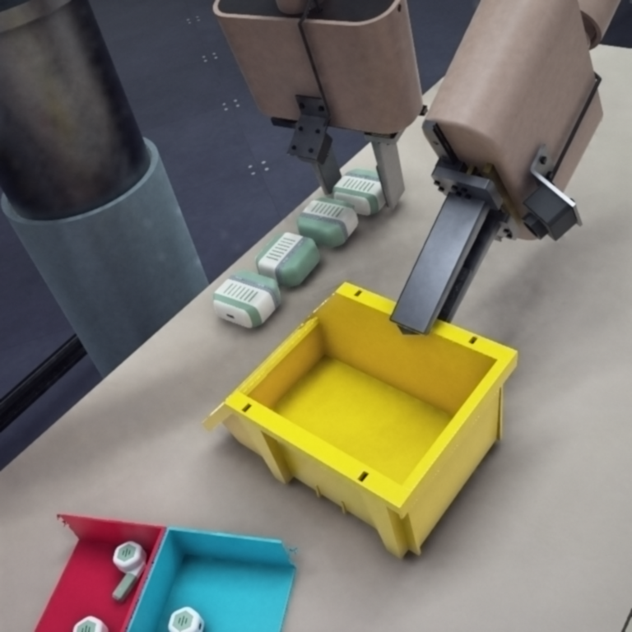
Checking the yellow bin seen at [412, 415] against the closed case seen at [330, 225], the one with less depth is the yellow bin.
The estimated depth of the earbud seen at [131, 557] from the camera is 40.9 cm.
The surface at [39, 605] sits 41.4 cm from the camera.
